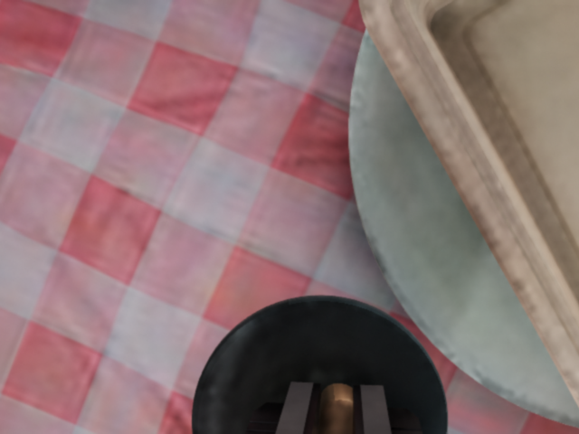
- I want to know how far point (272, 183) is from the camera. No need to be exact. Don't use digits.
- Twenty-five centimetres
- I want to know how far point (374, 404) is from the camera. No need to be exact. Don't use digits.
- Fourteen centimetres
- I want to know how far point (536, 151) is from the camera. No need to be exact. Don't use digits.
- Twenty-two centimetres
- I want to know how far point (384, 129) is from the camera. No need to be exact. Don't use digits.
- Twenty-three centimetres
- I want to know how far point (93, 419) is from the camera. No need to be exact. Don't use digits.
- Twenty-seven centimetres
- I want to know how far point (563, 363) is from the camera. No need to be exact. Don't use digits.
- Nineteen centimetres
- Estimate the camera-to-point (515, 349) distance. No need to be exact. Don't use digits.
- Twenty-three centimetres
